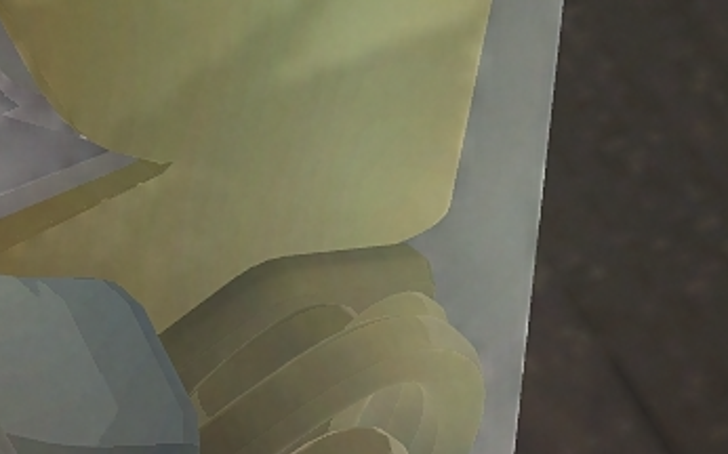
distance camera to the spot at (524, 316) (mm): 314
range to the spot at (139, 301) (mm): 248
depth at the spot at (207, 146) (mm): 228
